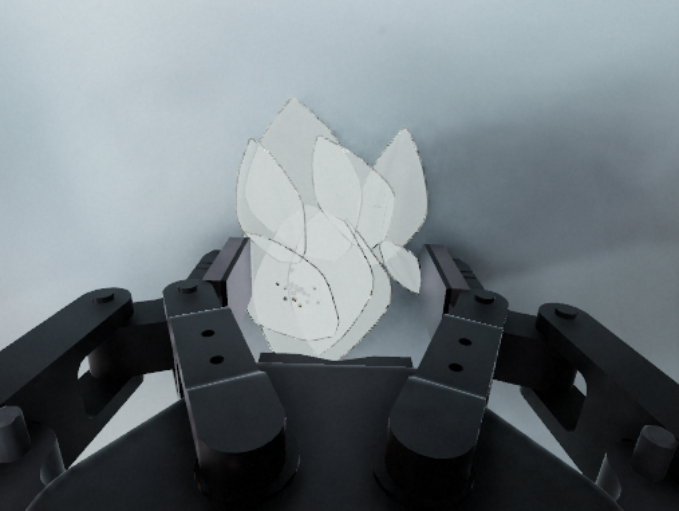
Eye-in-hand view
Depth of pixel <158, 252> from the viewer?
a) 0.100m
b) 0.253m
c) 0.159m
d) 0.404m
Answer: c)
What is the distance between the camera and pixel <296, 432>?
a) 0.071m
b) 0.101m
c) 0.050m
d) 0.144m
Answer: a)
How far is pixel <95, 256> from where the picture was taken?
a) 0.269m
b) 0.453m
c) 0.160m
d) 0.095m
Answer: c)
